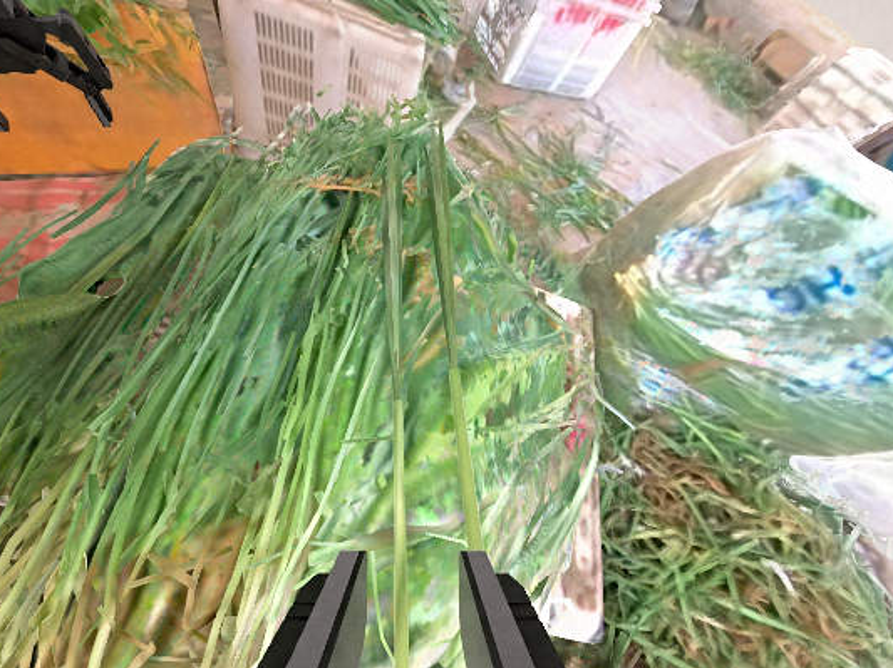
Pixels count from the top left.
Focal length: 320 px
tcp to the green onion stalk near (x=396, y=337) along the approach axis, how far Roughly 9.2 centimeters.
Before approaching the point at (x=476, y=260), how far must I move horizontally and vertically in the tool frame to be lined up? Right by 5.1 centimeters, up by 15.0 centimeters.
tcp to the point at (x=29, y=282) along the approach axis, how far Roughly 16.1 centimeters.
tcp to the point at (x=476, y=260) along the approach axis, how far Roughly 17.9 centimeters.
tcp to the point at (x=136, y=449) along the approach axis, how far Roughly 8.5 centimeters.
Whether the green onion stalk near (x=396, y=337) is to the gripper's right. no
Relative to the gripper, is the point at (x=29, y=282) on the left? yes
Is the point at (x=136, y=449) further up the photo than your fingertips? Yes.
